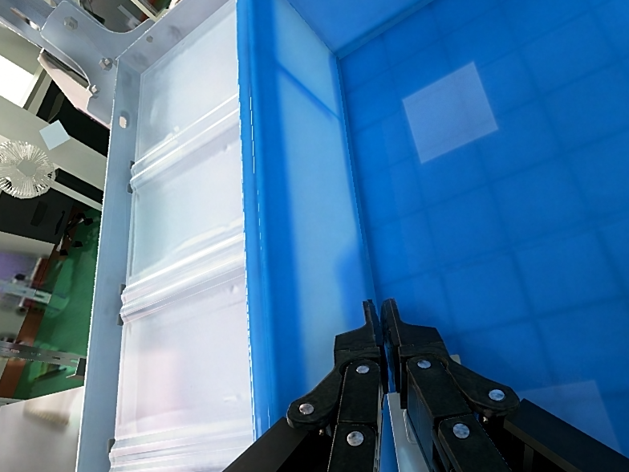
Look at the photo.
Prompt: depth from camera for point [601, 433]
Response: I'd estimate 12.7 centimeters.

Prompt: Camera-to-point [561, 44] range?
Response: The camera is 17.8 centimeters from point [561, 44].

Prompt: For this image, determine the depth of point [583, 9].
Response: Maybe 17.7 centimeters.

